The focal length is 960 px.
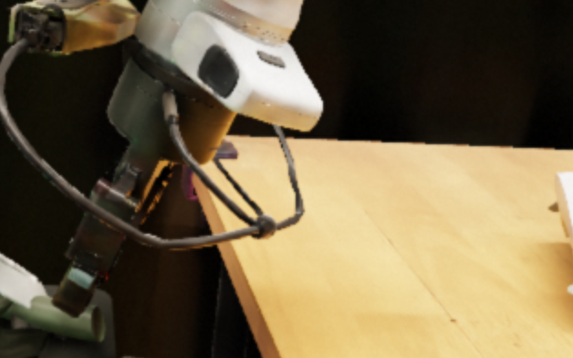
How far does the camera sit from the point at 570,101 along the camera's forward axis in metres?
1.251

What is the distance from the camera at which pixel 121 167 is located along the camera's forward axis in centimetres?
57.4

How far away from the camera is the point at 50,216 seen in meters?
1.127

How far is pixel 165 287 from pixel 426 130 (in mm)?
378

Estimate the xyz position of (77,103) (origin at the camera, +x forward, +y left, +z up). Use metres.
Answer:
(1.094, 0.242, 0.088)

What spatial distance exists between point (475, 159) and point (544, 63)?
0.182 metres

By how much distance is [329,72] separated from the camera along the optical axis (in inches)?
45.80

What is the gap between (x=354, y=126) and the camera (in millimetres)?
1193

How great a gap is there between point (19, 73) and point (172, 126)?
596mm

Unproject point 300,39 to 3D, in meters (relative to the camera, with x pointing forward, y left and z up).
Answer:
(1.143, -0.015, 0.165)

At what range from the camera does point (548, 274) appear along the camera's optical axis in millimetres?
838

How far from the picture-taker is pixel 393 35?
1.163 m

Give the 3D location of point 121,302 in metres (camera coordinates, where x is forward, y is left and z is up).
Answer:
(1.200, 0.209, -0.156)

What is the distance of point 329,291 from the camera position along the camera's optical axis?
75.1cm

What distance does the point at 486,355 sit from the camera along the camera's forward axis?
2.258 ft
